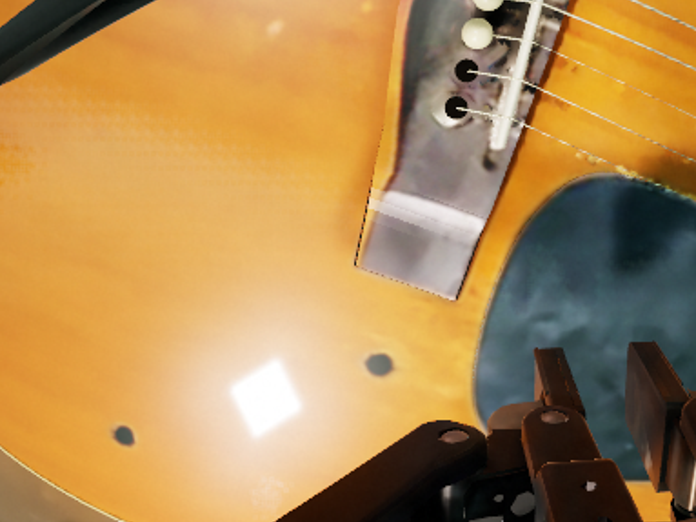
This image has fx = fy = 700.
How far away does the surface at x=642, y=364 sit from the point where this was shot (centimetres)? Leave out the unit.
14.5
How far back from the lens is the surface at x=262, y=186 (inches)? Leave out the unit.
7.8
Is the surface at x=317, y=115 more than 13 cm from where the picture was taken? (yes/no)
yes
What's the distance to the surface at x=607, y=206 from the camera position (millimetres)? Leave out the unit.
185
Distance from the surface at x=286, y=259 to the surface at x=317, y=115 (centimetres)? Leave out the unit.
4.3
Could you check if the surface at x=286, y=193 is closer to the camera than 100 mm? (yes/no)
no
